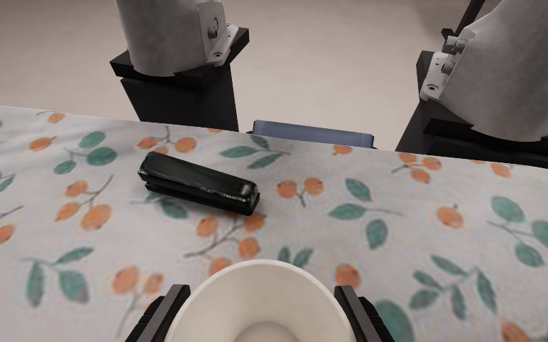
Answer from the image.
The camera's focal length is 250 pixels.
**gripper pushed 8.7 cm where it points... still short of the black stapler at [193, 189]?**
Yes

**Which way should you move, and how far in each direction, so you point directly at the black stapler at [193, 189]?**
Left by 7.0 cm; up by 1.1 cm

